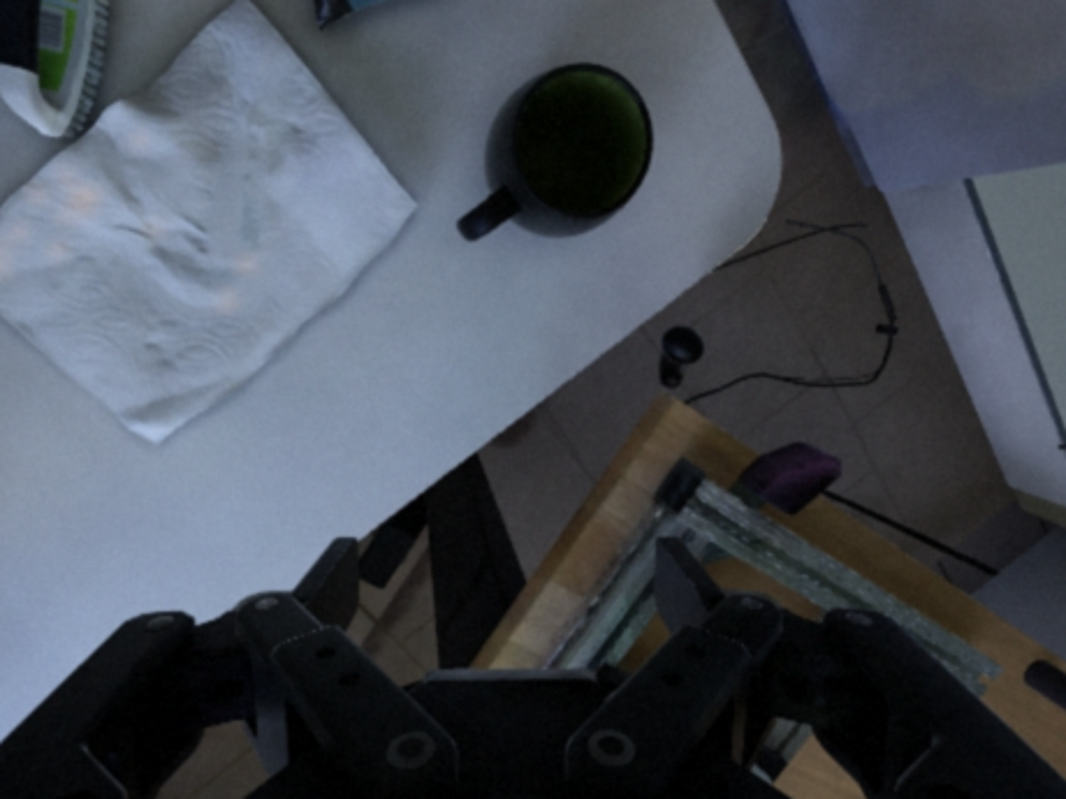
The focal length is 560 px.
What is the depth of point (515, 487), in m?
1.314
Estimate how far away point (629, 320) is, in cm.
48.4
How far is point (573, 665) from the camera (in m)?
0.437
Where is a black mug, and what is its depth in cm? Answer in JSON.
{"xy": [548, 181], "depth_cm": 44.0}
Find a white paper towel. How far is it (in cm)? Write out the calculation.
Position in the image: (209, 223)
Edges: (50, 358), (333, 102)
Apparent size = √((333 - 50)² + (358 - 102)²) = 382 px
Real size ≈ 27.8 cm
Distance = focal length · real size / apparent size = 560 · 27.8 / 382 = 40.8 cm
